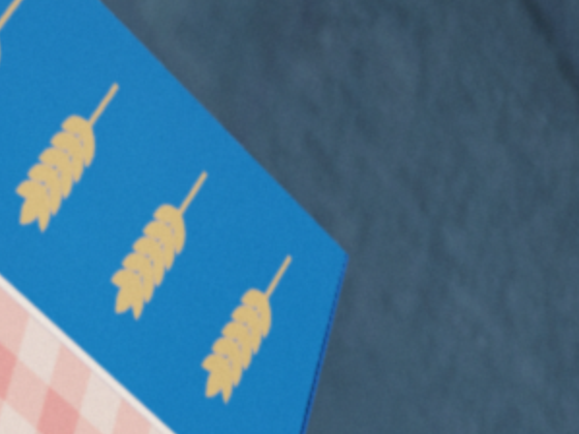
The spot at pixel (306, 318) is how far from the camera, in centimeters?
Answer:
65.4
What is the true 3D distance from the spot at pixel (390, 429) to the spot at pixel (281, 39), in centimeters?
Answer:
8.2
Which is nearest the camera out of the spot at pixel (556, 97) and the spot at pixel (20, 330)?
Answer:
spot at pixel (20, 330)
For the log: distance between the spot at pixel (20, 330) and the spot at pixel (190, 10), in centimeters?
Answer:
16.0
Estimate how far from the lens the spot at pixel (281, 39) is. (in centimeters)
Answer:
75.9
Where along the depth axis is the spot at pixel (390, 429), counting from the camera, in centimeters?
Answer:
76.4
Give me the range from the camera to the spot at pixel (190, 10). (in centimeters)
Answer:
73.4
